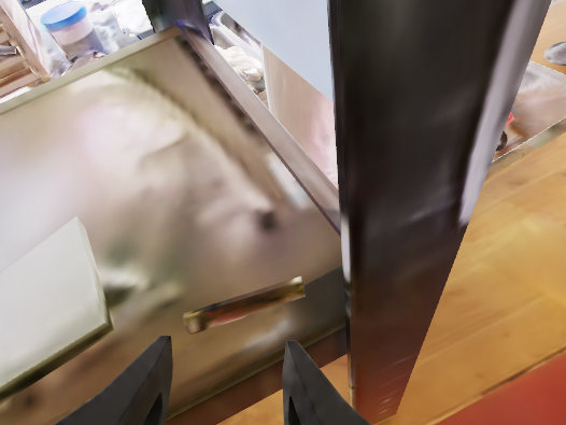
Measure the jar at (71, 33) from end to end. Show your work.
Real size: about 13.7 cm
Edge pixels: (59, 5), (81, 55)
Size in the image = sqrt((81 - 59)^2 + (55 - 5)^2) = 55 px
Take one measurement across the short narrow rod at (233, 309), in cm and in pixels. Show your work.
Real size: about 5.0 cm
Edge pixels: (184, 325), (303, 287)
Size in the image = sqrt((303 - 184)^2 + (325 - 287)^2) = 125 px
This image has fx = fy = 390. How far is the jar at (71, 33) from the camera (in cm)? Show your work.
Depth = focal length * real size / size in the image = 390 * 13.7 / 55 = 97.1 cm
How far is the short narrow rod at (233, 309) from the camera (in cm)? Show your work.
Depth = focal length * real size / size in the image = 390 * 5.0 / 125 = 15.6 cm
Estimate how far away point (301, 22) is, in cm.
16.1
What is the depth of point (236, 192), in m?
0.200
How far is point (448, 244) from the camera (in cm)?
12.0
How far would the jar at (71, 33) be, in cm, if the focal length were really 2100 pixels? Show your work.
Depth = focal length * real size / size in the image = 2100 * 13.7 / 55 = 523.1 cm
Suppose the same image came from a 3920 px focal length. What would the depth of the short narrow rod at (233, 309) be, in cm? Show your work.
Depth = focal length * real size / size in the image = 3920 * 5.0 / 125 = 156.8 cm
